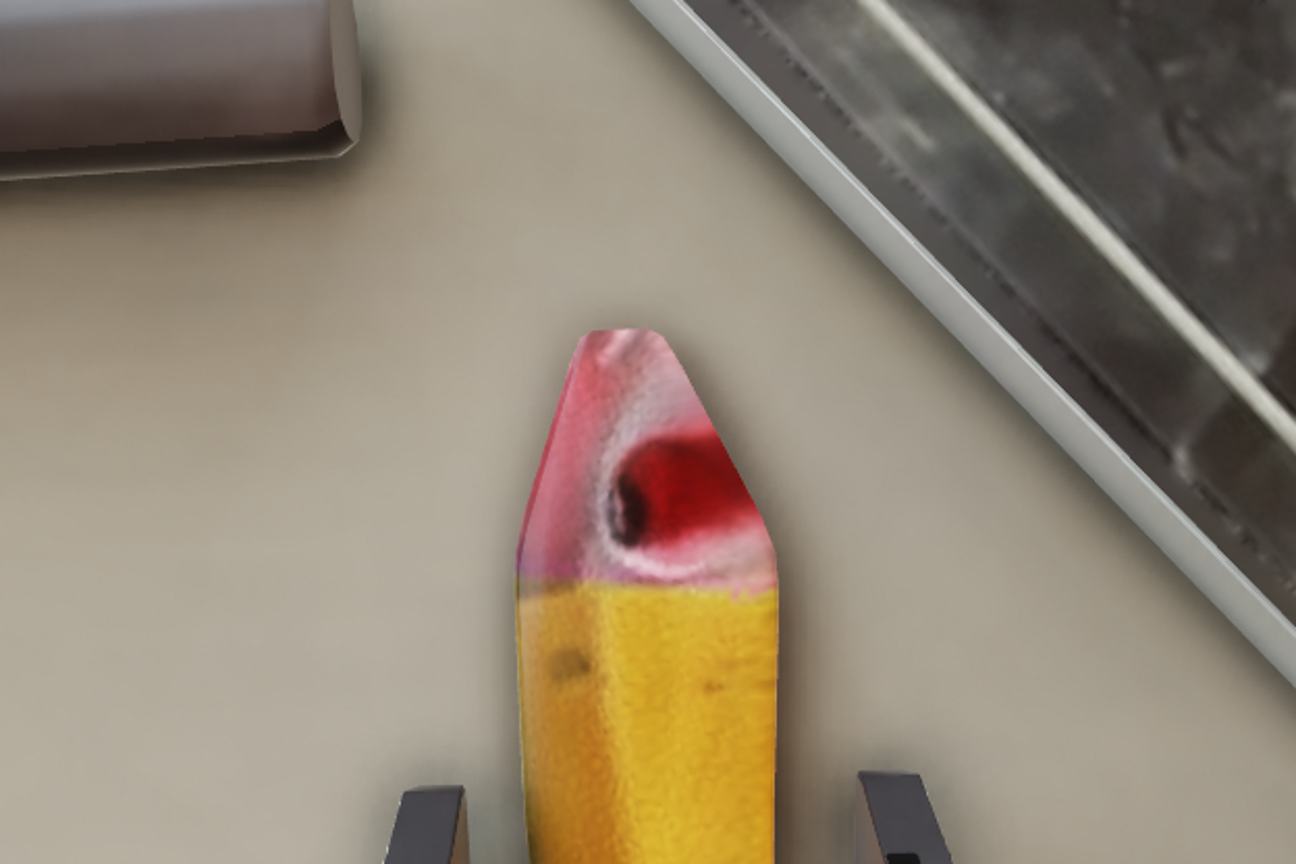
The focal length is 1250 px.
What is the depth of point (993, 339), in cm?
17.3
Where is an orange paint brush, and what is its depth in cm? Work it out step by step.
Pixel: (665, 622)
Opposite edges: (515, 599), (778, 599)
Span in pixels = 778 − 515 = 263 px
True span ≈ 3.8 cm
Depth = focal length × true span ÷ span in pixels = 1250 × 3.8 ÷ 263 = 18.1 cm
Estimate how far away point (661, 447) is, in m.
0.18
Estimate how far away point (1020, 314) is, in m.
0.17
